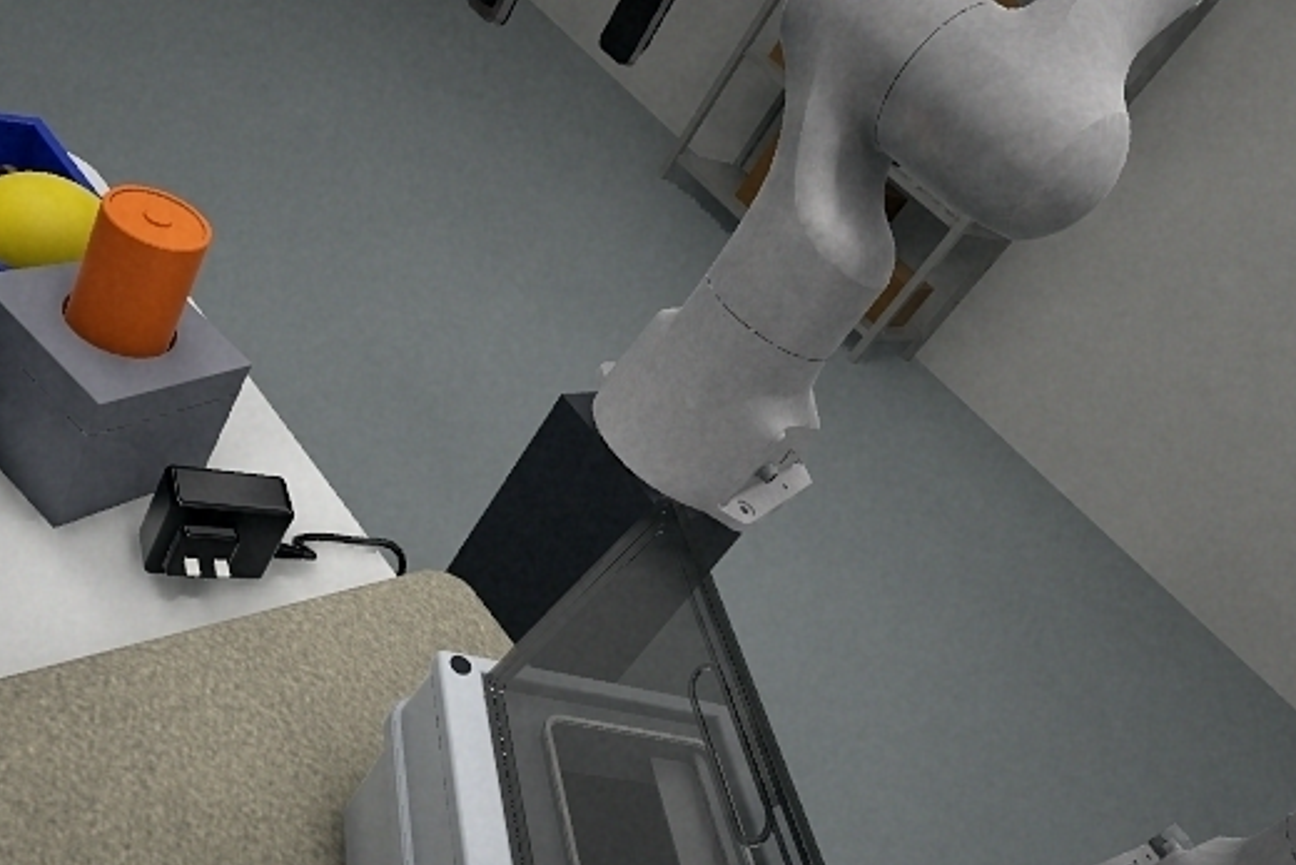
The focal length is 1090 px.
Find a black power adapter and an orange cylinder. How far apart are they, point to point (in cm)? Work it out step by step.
Black power adapter: at (250, 532), depth ~ 52.4 cm
Orange cylinder: at (150, 280), depth ~ 48.3 cm
Difference across the image ~ 12.0 cm
Depth difference = 52.4 - 48.3 = 4.1 cm
Distance = sqrt(difference across the image**2 + depth difference**2) = sqrt(12.0**2 + 4.1**2) = 12.7 cm
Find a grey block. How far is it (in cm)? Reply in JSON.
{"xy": [73, 464], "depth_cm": 49.3}
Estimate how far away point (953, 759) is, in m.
2.092
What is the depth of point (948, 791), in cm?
200.4
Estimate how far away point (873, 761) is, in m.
1.957
